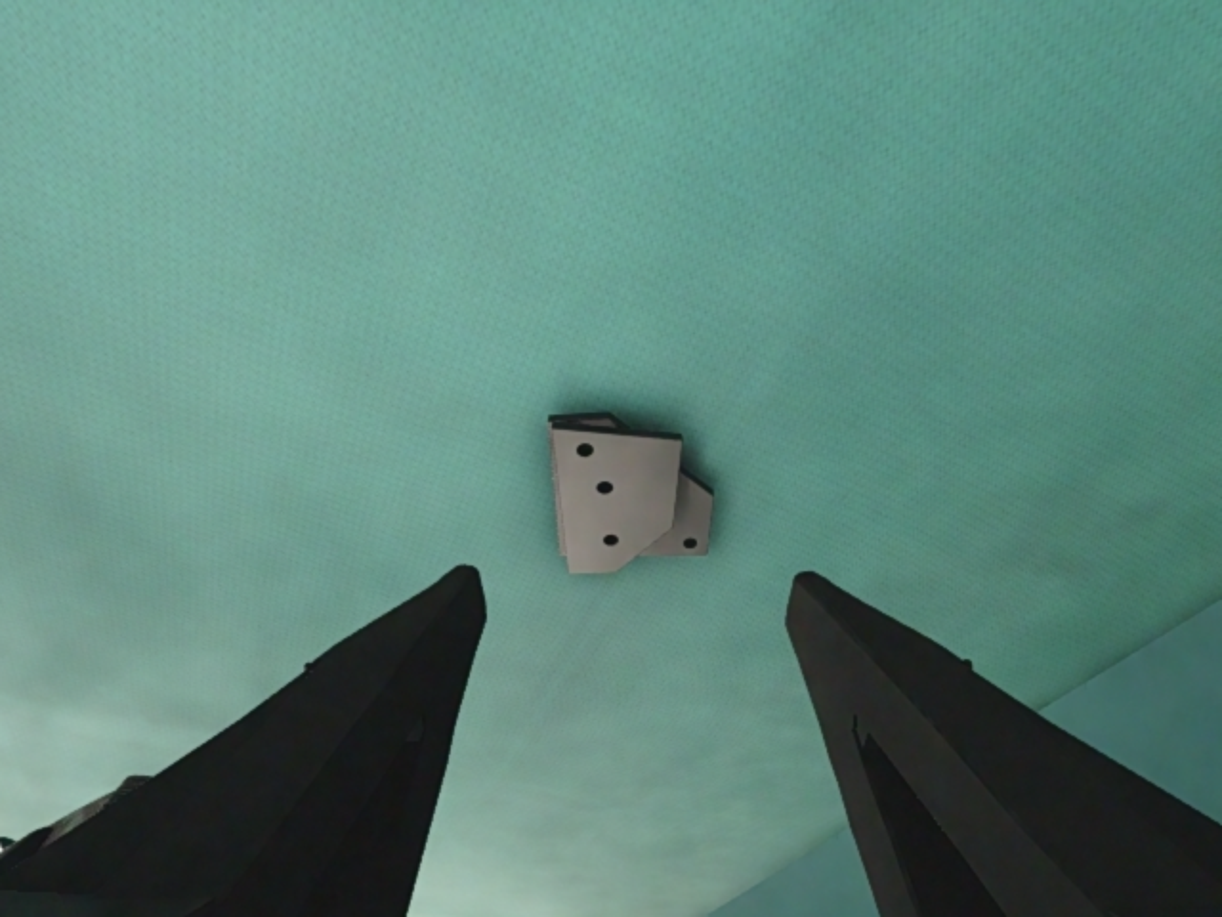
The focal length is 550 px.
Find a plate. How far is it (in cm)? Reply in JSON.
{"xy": [632, 495], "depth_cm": 17.6}
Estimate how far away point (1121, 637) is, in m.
0.233
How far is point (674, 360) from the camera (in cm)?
16.0
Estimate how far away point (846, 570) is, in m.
0.211
